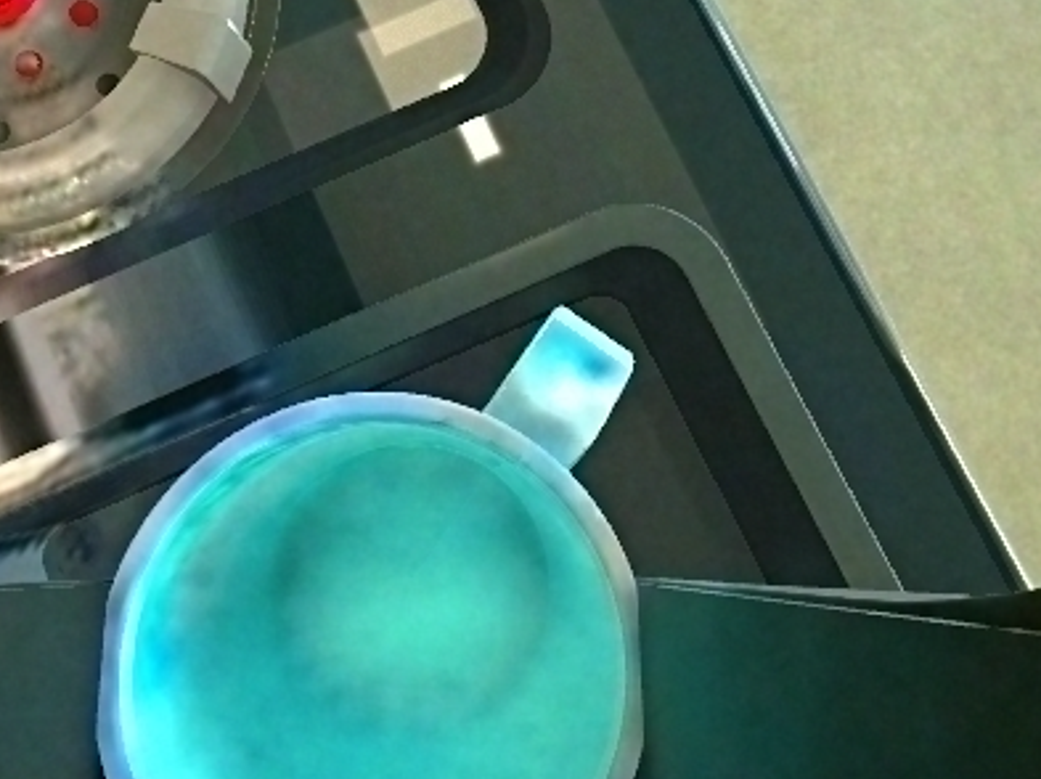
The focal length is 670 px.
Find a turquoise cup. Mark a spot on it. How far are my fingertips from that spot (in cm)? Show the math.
Where the fingertips would meet: at (387, 609), depth ≈ 9.0 cm
Turquoise cup: at (316, 735), depth ≈ 9.9 cm
Ahead = object depth − fingertip depth = 9.9 − 9.0 = 0.9 cm
Right of the fingertips ≈ -1.2 cm
Down from the fingertips ≈ 2.2 cm
Straight-line distance = √(ahead² + right² + down²) = √(0.9² + (-1.2)² + 2.2²) = 2.7 cm
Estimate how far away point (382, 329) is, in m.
0.10
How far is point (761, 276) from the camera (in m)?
0.10
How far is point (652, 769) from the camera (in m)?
0.07
